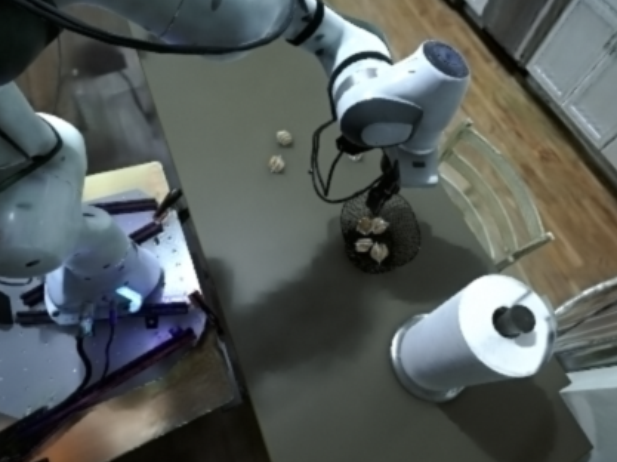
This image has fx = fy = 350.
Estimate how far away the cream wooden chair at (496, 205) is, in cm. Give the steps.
Actual span ≈ 43.5 cm
Endpoints: (450, 135), (529, 254)
Span in pixels = sqrt((529 - 450)^2 + (254 - 135)^2) = 143 px
Depth = focal length * actual span / span in pixels = 350 * 43.5 / 143 = 106.5 cm
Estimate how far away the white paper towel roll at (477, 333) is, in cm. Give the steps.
Actual span ≈ 14.3 cm
Endpoints: (469, 284), (486, 383)
Span in pixels = sqrt((486 - 469)^2 + (383 - 284)^2) = 100 px
Depth = focal length * actual span / span in pixels = 350 * 14.3 / 100 = 50.0 cm
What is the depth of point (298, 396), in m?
0.671
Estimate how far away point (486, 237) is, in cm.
114.0
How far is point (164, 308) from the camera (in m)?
0.786
